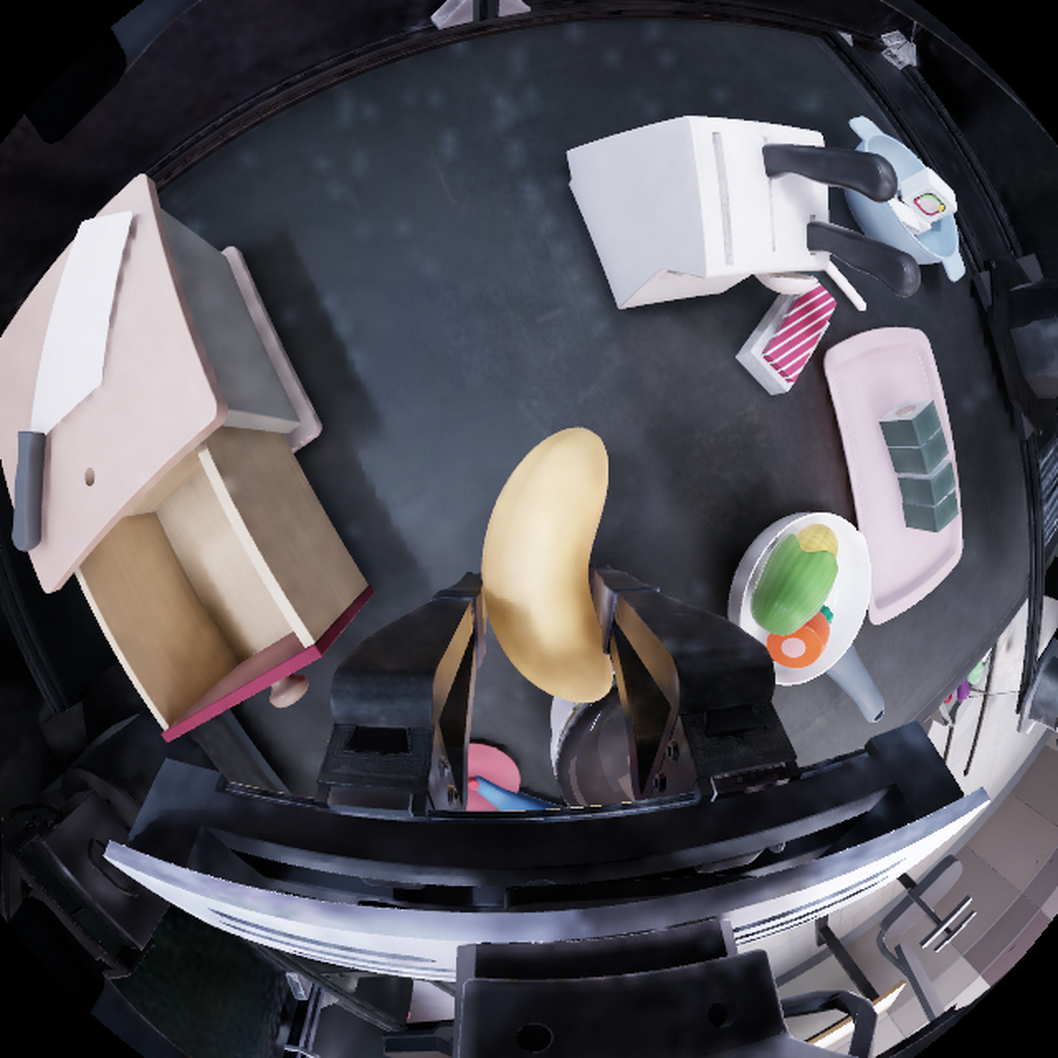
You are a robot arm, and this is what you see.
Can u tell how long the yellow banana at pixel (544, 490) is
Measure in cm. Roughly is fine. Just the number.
8
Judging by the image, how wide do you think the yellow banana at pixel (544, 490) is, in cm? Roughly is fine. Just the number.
3
